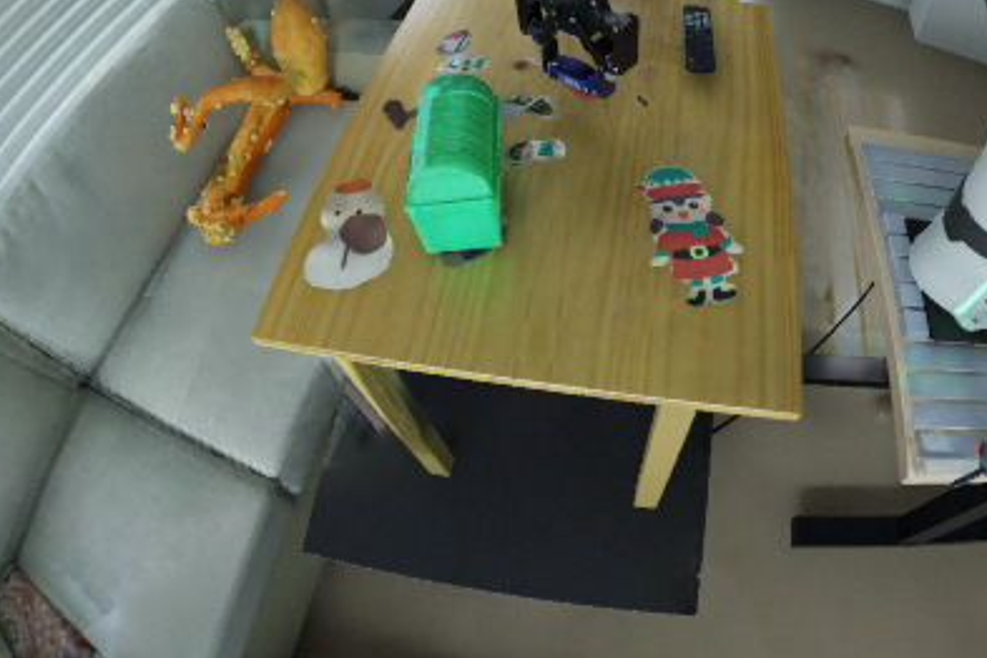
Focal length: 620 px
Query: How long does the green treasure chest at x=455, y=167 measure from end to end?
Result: 165mm.
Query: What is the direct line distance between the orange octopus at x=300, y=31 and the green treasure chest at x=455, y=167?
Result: 1187mm.
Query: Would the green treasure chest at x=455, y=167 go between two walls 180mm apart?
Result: Yes.
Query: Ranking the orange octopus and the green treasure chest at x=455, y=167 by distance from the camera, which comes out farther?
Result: The orange octopus.
